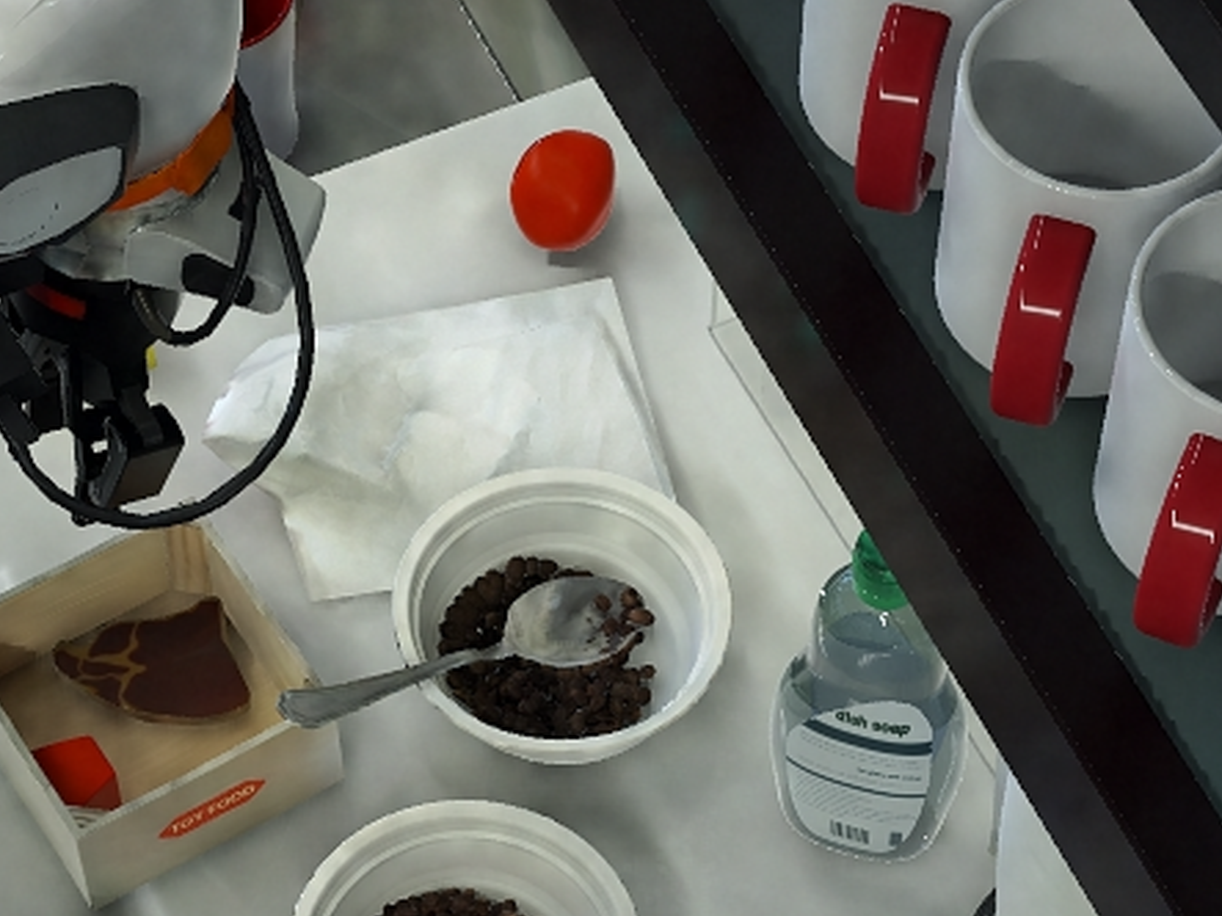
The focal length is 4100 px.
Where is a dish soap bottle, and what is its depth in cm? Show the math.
Position in the image: (862, 691)
Edges: (780, 678), (965, 765)
Size in the image = √((965 − 780)² + (765 − 678)²) = 204 px
True size ≈ 9.0 cm
Depth = focal length × true size ÷ size in the image = 4100 × 9.0 ÷ 204 = 180.9 cm
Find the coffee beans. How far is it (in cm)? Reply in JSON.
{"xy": [473, 914], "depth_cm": 183.3}
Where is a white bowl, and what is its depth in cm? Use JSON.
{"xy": [630, 544], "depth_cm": 192.5}
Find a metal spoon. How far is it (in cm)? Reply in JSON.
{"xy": [550, 605], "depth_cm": 191.9}
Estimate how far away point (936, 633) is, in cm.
120.8
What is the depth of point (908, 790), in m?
1.799
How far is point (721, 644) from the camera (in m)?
1.863
